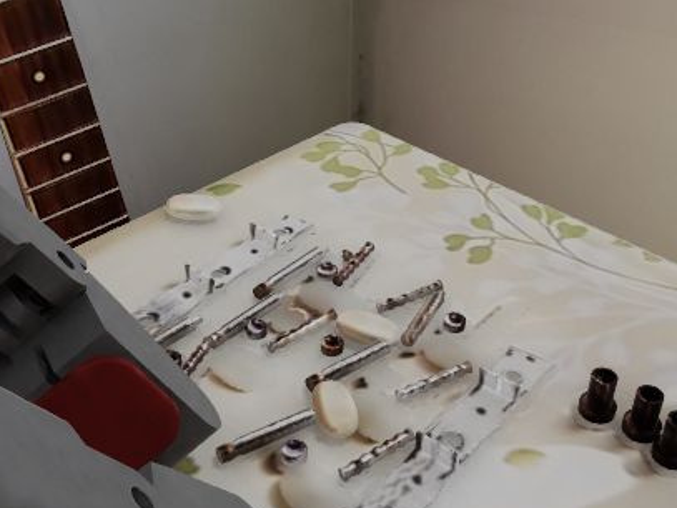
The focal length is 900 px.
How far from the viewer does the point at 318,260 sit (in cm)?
32.7

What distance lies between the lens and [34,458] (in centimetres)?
13.5

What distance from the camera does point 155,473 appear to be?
0.574 feet

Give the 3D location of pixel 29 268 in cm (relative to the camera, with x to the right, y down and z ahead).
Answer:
(-7.1, 0.3, 20.7)

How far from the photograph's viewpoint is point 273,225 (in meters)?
0.347

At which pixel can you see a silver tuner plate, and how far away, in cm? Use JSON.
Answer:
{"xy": [416, 493], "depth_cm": 24.2}

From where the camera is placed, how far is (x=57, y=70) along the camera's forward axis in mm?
446

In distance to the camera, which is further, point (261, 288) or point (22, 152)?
point (22, 152)

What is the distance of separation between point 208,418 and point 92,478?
84 millimetres

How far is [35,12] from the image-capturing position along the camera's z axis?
16.75 inches

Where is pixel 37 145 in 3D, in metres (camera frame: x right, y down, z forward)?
(-0.153, -0.055, 0.460)

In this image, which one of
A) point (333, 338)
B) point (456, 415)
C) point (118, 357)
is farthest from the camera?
point (333, 338)

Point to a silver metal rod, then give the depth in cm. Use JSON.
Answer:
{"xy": [223, 450], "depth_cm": 24.9}

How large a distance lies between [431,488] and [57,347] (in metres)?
0.104

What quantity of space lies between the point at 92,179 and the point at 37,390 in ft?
0.962

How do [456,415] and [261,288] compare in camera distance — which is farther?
[261,288]

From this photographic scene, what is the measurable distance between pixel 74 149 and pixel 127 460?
28.6cm

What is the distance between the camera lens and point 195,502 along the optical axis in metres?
0.182

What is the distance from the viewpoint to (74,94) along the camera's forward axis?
0.457 meters
